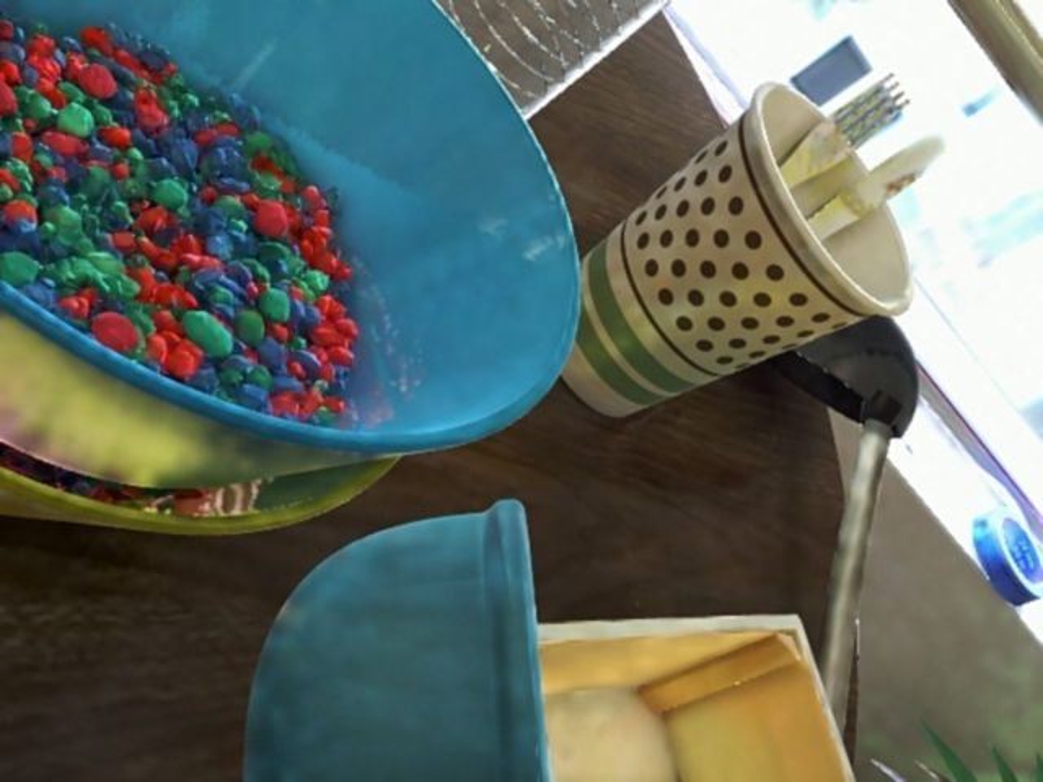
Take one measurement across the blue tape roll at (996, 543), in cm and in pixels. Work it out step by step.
Physical size ≈ 9.3 cm
Opposite edges: (987, 511), (1032, 600)
Apparent size = √((1032 - 987)² + (600 - 511)²) = 100 px
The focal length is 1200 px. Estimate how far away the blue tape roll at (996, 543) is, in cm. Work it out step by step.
Depth = focal length · physical size / apparent size = 1200 · 9.3 / 100 = 111.6 cm
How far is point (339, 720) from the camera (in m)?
0.12
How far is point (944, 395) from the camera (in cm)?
123.0
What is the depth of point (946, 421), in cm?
124.6
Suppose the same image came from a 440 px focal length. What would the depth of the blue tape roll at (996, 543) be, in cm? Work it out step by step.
Depth = focal length · physical size / apparent size = 440 · 9.3 / 100 = 40.9 cm
